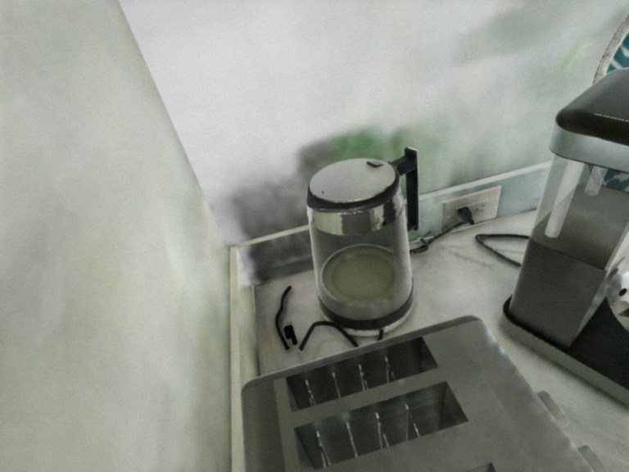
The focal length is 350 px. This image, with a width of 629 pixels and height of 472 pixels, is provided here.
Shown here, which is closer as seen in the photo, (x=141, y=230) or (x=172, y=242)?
(x=141, y=230)

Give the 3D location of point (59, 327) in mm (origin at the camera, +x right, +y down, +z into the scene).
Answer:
(-134, 48, 184)

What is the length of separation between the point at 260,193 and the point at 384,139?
23.1 centimetres

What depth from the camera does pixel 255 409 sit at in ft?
1.03

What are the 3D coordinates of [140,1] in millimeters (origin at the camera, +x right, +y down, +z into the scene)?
(-207, -278, 415)

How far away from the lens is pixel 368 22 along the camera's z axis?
480 millimetres

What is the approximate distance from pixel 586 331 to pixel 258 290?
1.751 ft

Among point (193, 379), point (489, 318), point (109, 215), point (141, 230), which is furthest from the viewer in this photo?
point (489, 318)

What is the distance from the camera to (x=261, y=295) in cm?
68.7

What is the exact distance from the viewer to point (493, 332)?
0.55 m

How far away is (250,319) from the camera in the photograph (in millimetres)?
599

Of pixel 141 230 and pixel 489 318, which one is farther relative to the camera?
pixel 489 318

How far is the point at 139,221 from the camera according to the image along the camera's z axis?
313 millimetres

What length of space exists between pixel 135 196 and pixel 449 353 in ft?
1.06

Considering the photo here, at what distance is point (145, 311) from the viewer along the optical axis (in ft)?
0.92

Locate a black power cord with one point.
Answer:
(482, 234)

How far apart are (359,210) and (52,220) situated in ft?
1.03

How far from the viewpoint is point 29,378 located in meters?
0.16

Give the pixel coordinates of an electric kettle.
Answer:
[374,256]
